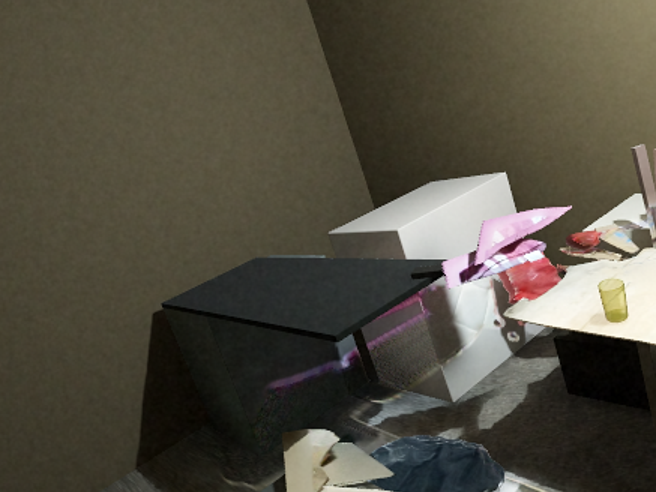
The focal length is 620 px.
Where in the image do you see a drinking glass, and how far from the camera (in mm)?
(610,300), 1501 mm

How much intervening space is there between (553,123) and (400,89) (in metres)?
0.859

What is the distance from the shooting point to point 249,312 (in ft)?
7.076

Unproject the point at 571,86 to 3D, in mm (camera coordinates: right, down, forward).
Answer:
(941, -618, 2348)

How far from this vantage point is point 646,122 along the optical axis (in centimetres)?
217.8

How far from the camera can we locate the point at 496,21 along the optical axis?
2493mm

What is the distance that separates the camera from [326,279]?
223.2 cm

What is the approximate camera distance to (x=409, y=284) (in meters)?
1.873

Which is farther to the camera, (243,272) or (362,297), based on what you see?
(243,272)

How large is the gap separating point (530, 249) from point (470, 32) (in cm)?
125.7

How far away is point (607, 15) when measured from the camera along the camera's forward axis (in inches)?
84.21

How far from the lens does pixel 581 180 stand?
2.473 meters

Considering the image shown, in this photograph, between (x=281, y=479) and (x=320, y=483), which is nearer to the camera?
(x=320, y=483)

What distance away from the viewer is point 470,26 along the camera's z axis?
102.21 inches

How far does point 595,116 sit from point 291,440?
1.635 metres

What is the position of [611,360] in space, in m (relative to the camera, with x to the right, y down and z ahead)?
(0.932, 0.377, 1.993)

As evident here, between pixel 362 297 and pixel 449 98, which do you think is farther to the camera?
pixel 449 98

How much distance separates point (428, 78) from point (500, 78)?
0.409 m
